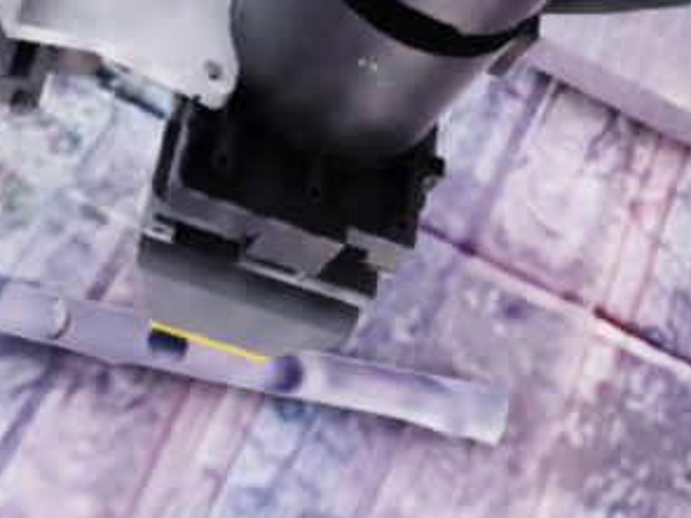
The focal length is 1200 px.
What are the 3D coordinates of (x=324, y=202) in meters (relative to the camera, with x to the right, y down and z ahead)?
(-0.005, -0.013, 0.283)

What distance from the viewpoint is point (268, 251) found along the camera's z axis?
282 millimetres

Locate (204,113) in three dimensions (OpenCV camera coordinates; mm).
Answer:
(-33, -34, 280)

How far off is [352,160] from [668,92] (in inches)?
11.37

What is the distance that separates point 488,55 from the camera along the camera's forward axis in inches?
10.12

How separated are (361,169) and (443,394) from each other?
0.573 feet

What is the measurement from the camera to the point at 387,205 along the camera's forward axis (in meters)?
0.291

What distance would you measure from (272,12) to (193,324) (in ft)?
0.317

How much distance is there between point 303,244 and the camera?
0.910 feet

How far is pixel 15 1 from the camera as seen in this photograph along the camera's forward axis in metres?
0.268

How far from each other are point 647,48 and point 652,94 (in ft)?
0.076

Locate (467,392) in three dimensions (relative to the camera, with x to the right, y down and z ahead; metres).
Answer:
(0.046, 0.050, 0.449)

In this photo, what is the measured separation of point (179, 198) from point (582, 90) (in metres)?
0.322

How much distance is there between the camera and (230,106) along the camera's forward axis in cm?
27.9

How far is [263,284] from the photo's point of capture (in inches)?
12.06

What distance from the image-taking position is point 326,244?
276 mm

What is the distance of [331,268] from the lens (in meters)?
0.304
